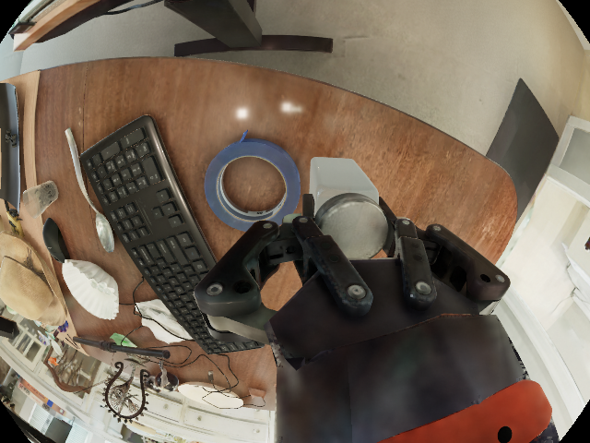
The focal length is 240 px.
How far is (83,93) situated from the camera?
203 millimetres

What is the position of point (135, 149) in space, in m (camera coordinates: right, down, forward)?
(-0.197, -0.088, 0.237)

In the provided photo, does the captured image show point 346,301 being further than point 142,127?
No

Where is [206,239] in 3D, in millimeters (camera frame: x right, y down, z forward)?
(-124, 25, 313)

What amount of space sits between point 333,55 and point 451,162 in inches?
31.65

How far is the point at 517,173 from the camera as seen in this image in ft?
3.298

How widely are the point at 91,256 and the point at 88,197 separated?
0.150 metres

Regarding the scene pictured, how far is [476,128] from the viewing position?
2.985ft

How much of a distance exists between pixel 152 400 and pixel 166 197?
179.2 cm

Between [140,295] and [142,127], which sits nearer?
[142,127]

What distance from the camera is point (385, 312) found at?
72 mm

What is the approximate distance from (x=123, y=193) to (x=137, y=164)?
0.159ft

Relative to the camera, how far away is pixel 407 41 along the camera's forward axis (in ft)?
2.428

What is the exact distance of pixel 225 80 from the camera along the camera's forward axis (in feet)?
0.718

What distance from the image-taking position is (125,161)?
0.240m

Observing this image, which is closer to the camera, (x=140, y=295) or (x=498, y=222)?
(x=498, y=222)

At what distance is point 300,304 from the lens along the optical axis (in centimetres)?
7.7
